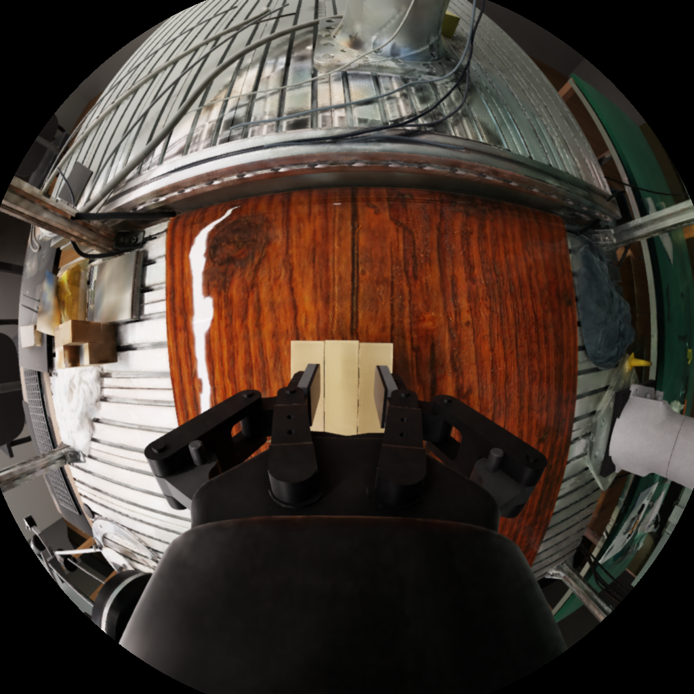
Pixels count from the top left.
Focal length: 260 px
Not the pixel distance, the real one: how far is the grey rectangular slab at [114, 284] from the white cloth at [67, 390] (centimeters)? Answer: 25.1 cm
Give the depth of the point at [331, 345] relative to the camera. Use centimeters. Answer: 18.4 cm
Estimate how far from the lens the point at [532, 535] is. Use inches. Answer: 12.1 in
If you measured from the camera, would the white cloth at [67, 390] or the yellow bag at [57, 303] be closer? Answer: the yellow bag
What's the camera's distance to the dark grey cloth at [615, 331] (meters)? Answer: 0.253 m
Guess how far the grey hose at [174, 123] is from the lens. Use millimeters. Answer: 178 mm
